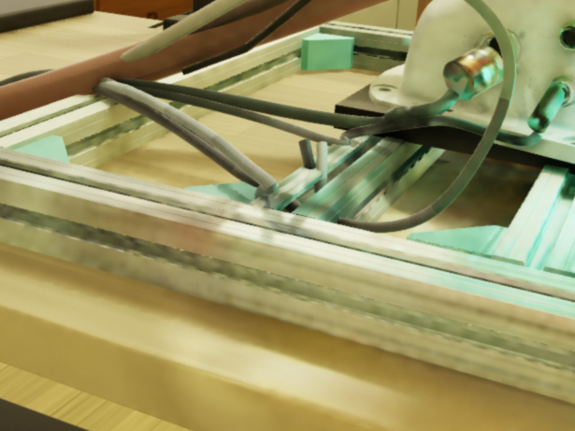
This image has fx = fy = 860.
Between the grey cable seen at (212, 136) and the laptop seen at (26, 8), what's the distance in m? Just the number.
0.568
ok so the laptop seen at (26, 8) and the grey cable seen at (212, 136), which one is further away from the camera in this shot
laptop
Based on this photo, what's the distance between the spot at pixel (559, 346) and the spot at pixel (543, 138) in m? Just the number.
0.173
Please determine how far apart the spot at pixel (128, 409) and the spot at pixel (127, 409) are. Use m. Just the number.
0.003
For the spot at pixel (543, 138) and the spot at pixel (559, 346), whose distance to the camera is larger?
spot at pixel (543, 138)
depth from camera for the spot at pixel (44, 211)
Use m. Just the number.
0.421
Compute the norm of the vector from the spot at pixel (44, 211) to the spot at pixel (248, 139). Use m. Just the number.
0.220
camera to the spot at pixel (127, 409) distance pls
Use m. Just the number.
1.533
